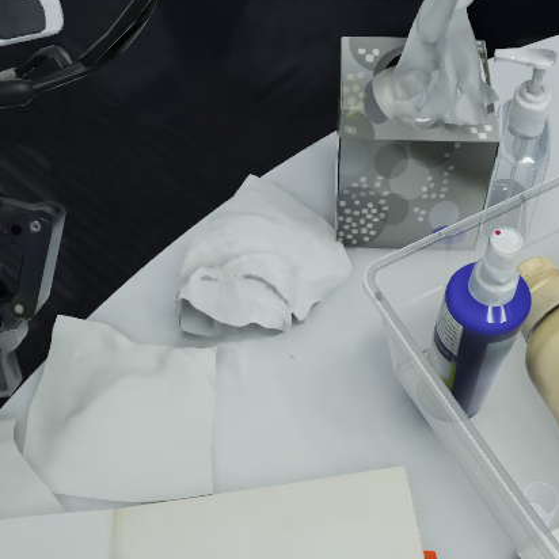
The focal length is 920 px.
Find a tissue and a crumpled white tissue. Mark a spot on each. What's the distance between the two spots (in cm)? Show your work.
Tissue: at (98, 451), depth ≈ 62.6 cm
Crumpled white tissue: at (296, 267), depth ≈ 69.7 cm
Gap across the image ≈ 17.7 cm
Depth gap = 69.7 - 62.6 = 7.1 cm
Total distance = √(gap across the image² + depth gap²) = √(17.7² + 7.1²) = 19.1 cm
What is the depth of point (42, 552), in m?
0.540
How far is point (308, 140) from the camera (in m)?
1.827
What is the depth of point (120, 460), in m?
0.623
